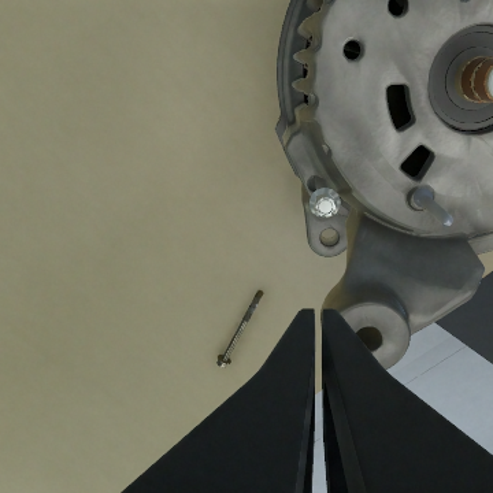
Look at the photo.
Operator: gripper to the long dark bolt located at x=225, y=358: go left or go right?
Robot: left
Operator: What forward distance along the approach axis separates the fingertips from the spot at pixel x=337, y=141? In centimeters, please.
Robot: 8
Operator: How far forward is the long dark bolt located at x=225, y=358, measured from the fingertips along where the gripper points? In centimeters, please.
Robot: 17
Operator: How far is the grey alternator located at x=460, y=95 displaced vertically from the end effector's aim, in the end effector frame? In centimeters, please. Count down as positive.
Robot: -3
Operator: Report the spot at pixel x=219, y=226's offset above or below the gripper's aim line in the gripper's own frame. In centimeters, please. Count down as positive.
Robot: 7
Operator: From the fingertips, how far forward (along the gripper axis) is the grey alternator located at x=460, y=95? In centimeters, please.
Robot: 8
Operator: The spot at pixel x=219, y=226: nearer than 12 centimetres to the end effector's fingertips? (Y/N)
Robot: N
